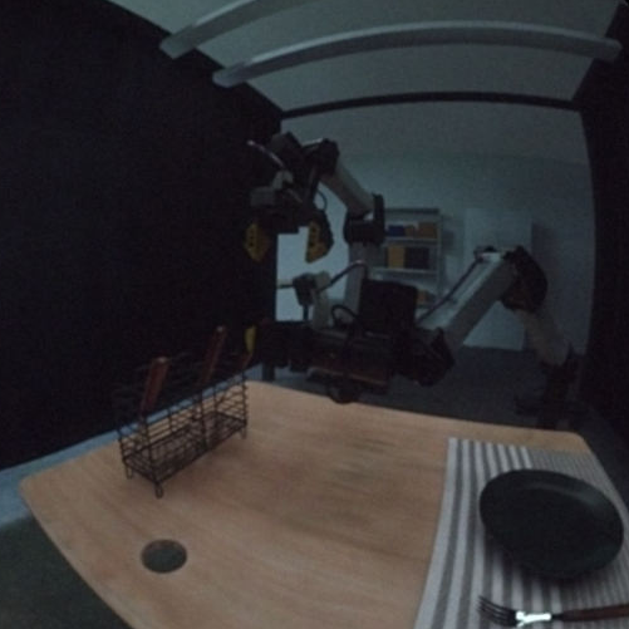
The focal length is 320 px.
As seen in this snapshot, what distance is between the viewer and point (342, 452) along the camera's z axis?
0.48 metres

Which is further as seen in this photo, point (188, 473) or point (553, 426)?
point (553, 426)

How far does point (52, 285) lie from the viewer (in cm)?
89.9

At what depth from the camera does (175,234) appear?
4.769 ft

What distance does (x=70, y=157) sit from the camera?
0.88 metres

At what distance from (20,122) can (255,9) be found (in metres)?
1.06

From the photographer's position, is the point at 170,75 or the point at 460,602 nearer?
the point at 460,602

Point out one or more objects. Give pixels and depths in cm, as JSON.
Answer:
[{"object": "black wire utensil holder", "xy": [225, 437], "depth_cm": 44.5}, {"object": "brown-handled knife", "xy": [148, 394], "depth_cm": 29.7}, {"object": "black round plate", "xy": [546, 512], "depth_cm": 28.2}]

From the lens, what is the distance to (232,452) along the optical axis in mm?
462

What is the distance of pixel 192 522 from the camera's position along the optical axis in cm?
29.6

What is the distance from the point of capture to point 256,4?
2.947 feet

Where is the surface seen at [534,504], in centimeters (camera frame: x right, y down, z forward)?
(29.6, 24.3, 30.4)

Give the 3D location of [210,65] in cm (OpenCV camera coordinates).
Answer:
(-55.9, -144.7, 140.6)

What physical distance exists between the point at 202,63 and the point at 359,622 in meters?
2.17

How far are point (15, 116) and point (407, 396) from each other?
72.12 inches

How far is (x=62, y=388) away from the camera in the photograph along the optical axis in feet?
3.14

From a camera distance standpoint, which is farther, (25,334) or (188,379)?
(188,379)

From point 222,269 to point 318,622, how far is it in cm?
181.0
